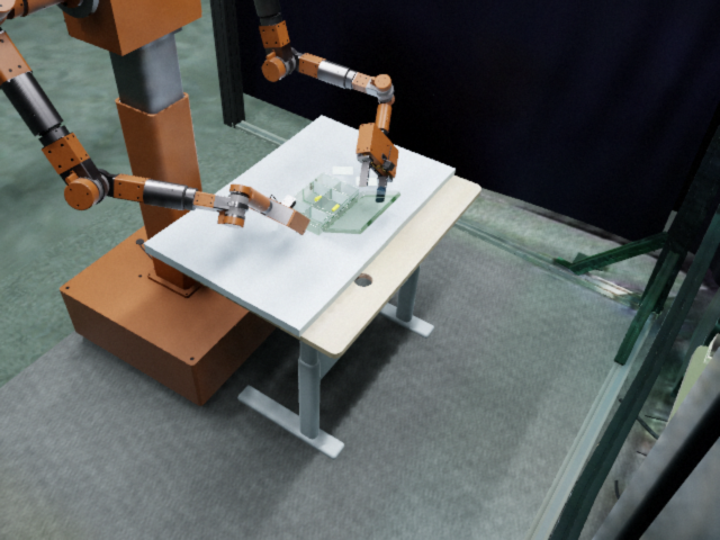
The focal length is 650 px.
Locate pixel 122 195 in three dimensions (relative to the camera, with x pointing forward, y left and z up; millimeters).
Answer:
(1434, 524, 165)

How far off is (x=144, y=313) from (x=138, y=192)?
682 millimetres

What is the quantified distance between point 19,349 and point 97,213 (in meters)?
0.73

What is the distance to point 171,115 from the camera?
169.4 centimetres

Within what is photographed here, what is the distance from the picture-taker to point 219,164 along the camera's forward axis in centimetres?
303.0

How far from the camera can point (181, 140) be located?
1.77 metres

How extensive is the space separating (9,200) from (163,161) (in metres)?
1.41

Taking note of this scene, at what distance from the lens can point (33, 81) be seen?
4.302ft

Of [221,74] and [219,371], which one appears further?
[221,74]

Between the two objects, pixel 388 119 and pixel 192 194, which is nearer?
pixel 192 194

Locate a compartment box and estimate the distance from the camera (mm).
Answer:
[367, 214], 1713 mm

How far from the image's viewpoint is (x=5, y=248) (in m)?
2.56

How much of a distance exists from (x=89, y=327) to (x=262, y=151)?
132.6 cm

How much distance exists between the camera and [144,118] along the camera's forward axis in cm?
166.0

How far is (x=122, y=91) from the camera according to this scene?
1.66m

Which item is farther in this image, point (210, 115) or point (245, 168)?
point (210, 115)

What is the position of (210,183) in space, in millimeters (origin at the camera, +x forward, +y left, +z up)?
(2921, 669, 386)

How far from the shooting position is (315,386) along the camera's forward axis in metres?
1.81
